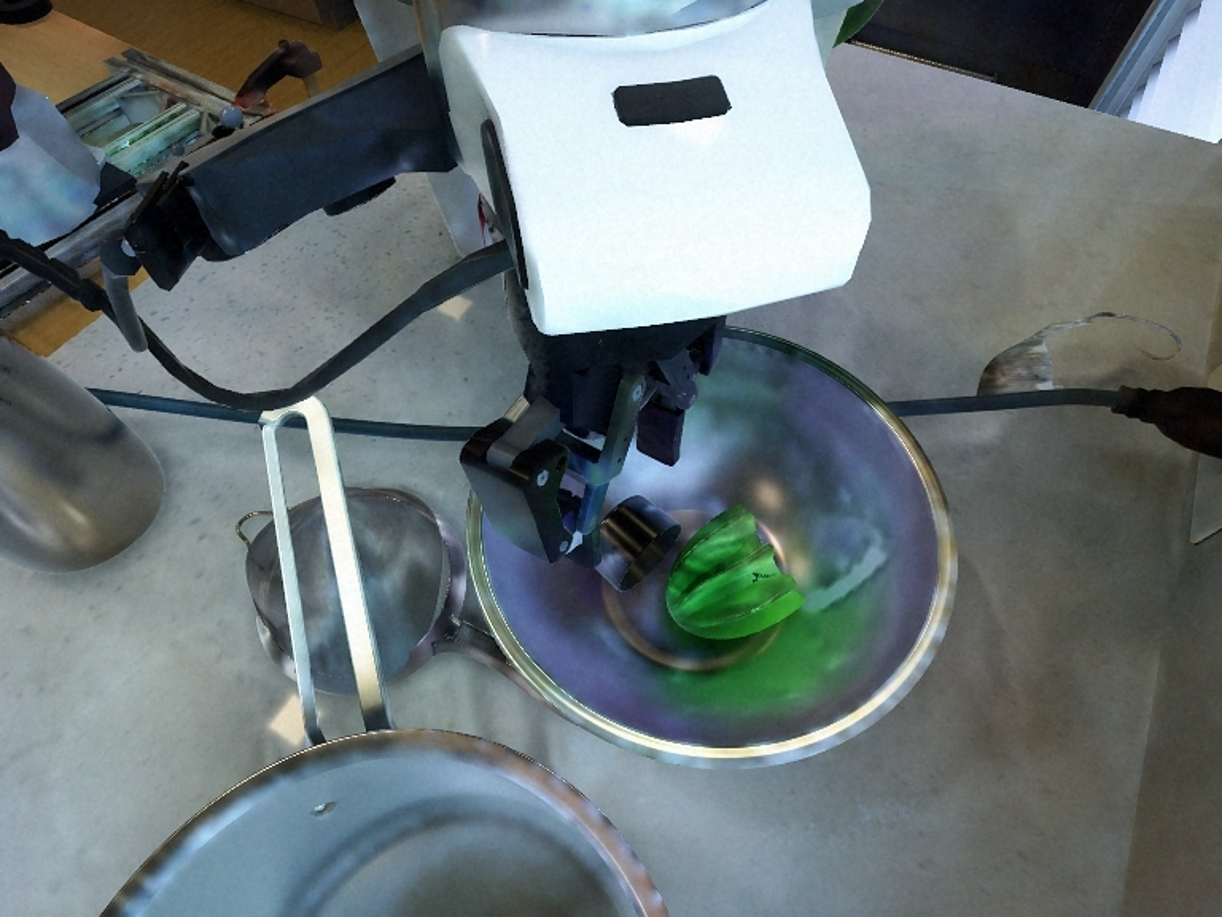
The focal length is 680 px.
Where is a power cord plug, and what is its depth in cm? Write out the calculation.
Position in the image: (1160, 408)
Opposite edges: (1165, 435), (1181, 387)
Size in pixels = sqrt((1181 - 1165)^2 + (435 - 387)^2) = 51 px
Real size: about 2.4 cm
Depth = focal length * real size / size in pixels = 680 * 2.4 / 51 = 32.0 cm
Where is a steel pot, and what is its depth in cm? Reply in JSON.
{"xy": [358, 796], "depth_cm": 24.2}
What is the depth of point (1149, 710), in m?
0.310
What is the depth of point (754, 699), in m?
0.297
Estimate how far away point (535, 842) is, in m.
0.279
